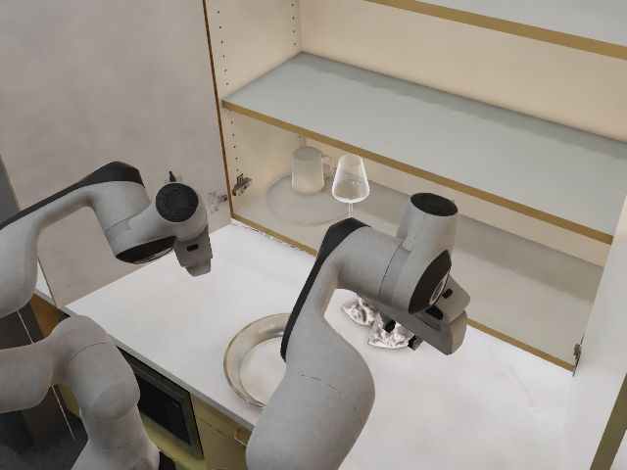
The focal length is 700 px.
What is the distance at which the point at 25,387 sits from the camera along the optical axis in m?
1.204

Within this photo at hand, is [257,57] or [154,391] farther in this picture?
[154,391]

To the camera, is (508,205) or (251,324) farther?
(251,324)

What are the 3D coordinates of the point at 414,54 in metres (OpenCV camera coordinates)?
(0.220, -0.391, 1.509)

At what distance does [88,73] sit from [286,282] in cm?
91.5

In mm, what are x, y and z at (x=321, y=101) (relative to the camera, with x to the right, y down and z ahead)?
(18, -287, 1495)

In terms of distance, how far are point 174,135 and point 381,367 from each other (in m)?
0.771

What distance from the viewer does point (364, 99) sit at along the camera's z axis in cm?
149.5

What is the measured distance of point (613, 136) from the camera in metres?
1.339

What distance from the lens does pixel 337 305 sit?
1936 mm

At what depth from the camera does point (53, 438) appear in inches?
103.28

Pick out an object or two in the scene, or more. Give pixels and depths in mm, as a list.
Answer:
- cabinet shelf [477,149]: 1327 mm
- steel bowl [245,345]: 1790 mm
- wine glass [355,191]: 1482 mm
- white mug [306,177]: 1698 mm

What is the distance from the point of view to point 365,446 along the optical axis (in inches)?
62.29

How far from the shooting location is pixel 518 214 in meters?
1.571

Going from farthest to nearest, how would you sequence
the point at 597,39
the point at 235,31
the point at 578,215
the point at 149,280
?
the point at 149,280 → the point at 235,31 → the point at 578,215 → the point at 597,39

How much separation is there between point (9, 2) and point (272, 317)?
3.238 ft

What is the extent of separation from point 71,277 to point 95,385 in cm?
31.2

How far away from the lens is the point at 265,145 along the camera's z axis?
1.715 meters
